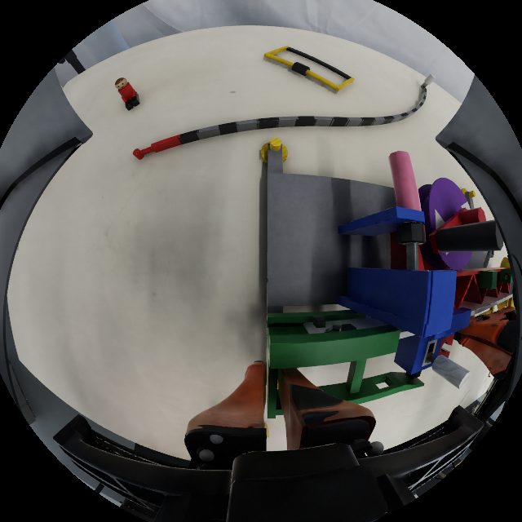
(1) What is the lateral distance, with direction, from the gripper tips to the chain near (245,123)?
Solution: Left 2.0 cm
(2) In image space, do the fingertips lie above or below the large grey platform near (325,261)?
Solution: Below
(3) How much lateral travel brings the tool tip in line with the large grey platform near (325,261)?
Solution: Right 4.1 cm
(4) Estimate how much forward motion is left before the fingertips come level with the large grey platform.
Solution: 3.4 cm
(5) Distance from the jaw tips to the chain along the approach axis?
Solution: 4.6 cm
